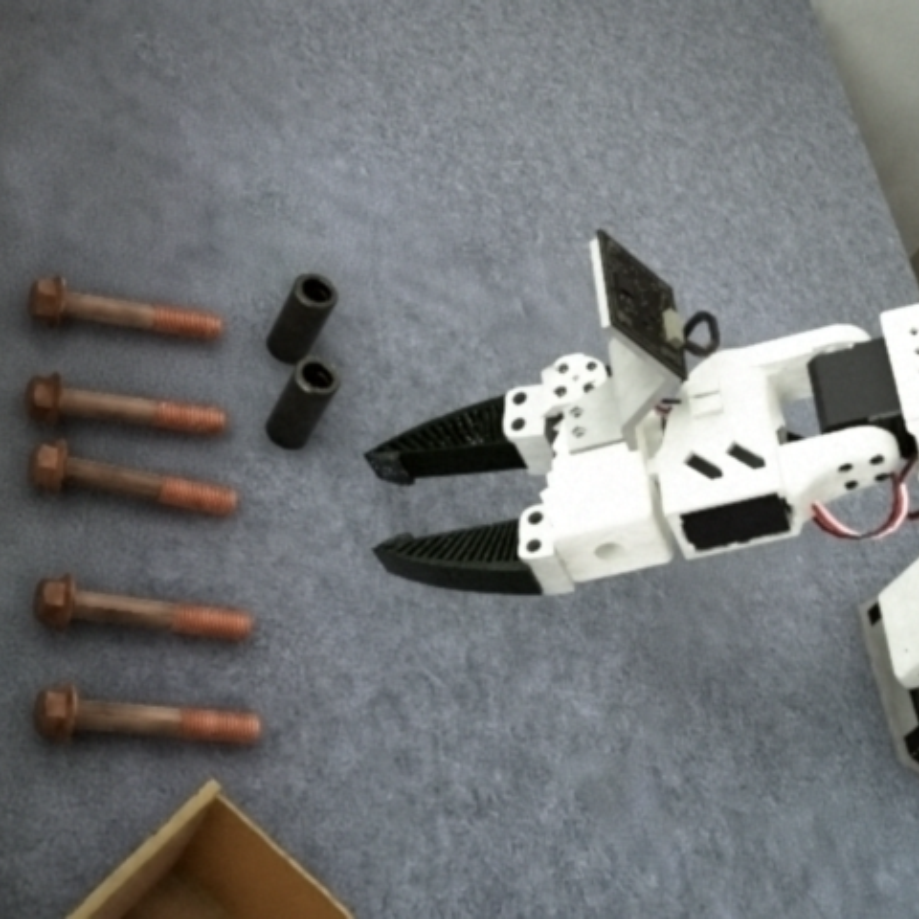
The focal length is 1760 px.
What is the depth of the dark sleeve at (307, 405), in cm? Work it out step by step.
Actual size ≈ 1.8 cm
Edges: (281, 392), (323, 414)
Apparent size = sqrt((323 - 281)^2 + (414 - 392)^2) = 47 px
Depth = focal length * actual size / apparent size = 1760 * 1.8 / 47 = 67.4 cm
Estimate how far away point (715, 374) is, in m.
0.582
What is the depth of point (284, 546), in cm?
64.1
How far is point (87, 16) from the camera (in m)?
0.765
